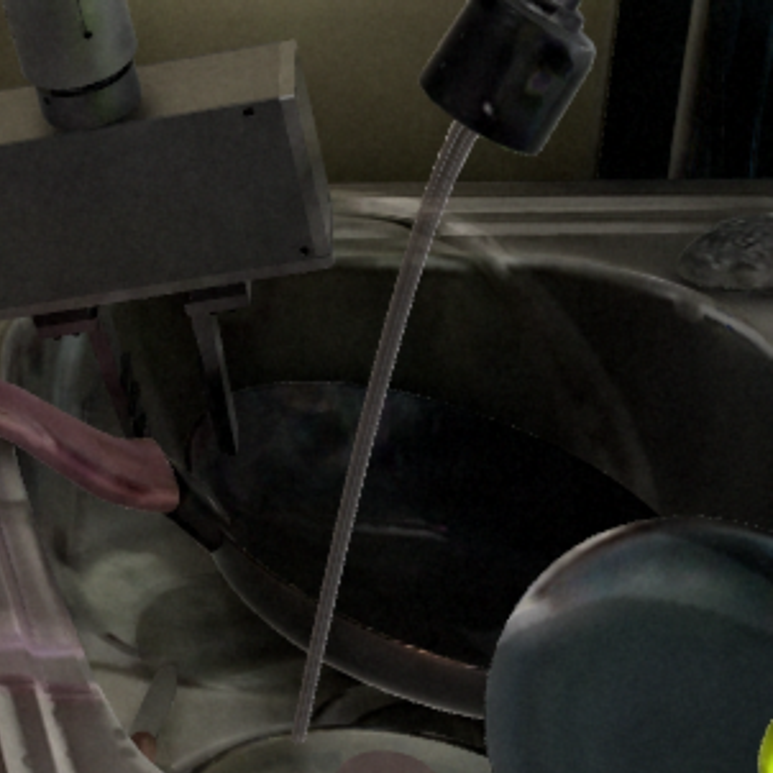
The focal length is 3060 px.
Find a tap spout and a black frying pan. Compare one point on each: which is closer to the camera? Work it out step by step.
Tap spout: pixel (495, 80), depth ≈ 106.8 cm
Black frying pan: pixel (290, 533), depth ≈ 136.4 cm
Compare the depths: 106.8 < 136.4
Answer: tap spout
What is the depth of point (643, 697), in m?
1.235
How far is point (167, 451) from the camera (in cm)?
143.2
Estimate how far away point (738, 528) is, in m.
1.247
